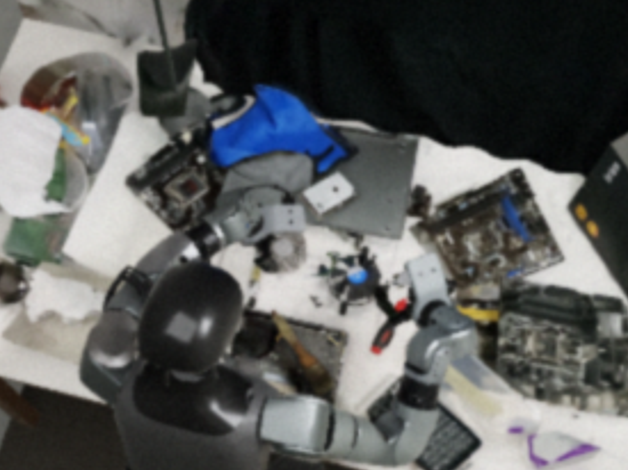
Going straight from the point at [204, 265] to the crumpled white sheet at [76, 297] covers 2 feet.
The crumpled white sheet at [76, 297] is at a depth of 5 feet.
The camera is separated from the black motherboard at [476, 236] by 5 feet.
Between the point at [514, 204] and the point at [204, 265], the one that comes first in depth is the point at [204, 265].
